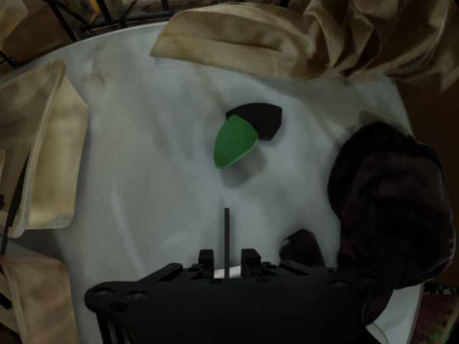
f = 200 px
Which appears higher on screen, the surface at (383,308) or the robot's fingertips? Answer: The robot's fingertips.
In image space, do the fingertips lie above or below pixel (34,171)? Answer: Below.
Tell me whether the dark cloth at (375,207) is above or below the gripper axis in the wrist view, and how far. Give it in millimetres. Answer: Up 23 mm.
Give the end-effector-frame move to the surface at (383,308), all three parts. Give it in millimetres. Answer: Right 152 mm, then down 77 mm, then forward 8 mm.
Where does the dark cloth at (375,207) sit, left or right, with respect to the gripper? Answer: Right.
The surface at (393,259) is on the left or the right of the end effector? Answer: Right.
